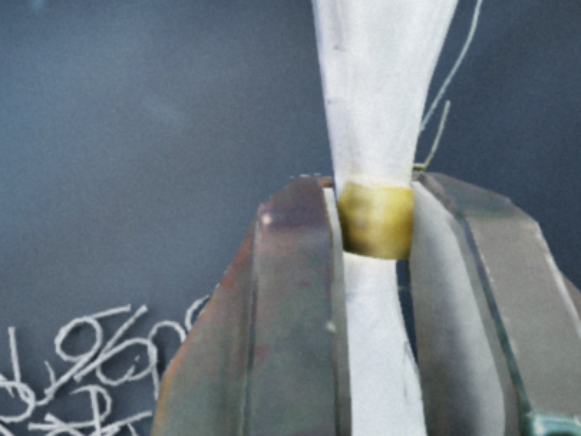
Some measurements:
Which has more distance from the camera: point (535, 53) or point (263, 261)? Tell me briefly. My answer is point (535, 53).
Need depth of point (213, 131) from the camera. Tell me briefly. I'd say 169 millimetres.
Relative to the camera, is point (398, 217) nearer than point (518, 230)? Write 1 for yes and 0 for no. 0
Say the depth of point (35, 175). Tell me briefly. Looks like 168 millimetres.
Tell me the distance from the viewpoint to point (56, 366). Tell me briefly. I'd estimate 164 millimetres.
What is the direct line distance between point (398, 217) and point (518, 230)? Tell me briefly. They're about 26 millimetres apart.
